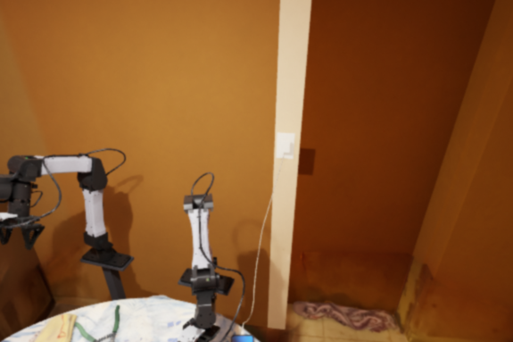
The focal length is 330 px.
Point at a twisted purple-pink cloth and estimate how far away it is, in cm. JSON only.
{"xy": [378, 319], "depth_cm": 205.2}
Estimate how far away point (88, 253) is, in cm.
143.7
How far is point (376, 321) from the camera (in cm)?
205.1
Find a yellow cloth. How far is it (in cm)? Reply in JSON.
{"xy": [59, 334], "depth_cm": 107.7}
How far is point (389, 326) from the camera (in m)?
2.05
